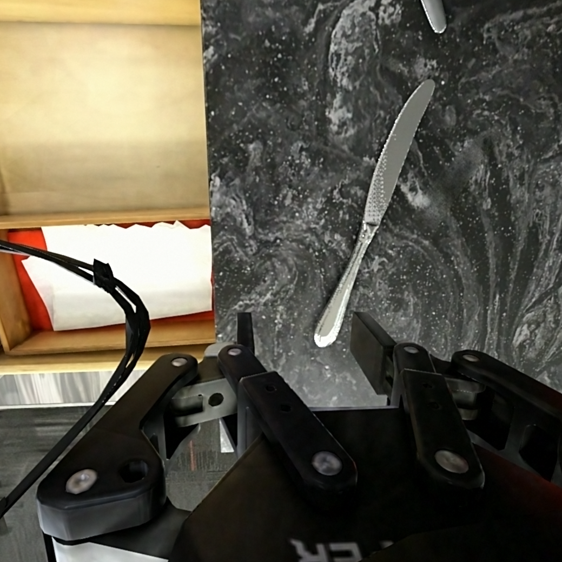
The depth offset of the point at (x=377, y=185) relative to the point at (x=286, y=449) is 8 inches.
The distance from the camera to the silver knife at (x=329, y=332) is 12 inches.
Looking through the camera, the silver fork at (x=433, y=4) is about 10 inches away.
The depth of the point at (x=523, y=293) is 13 inches.
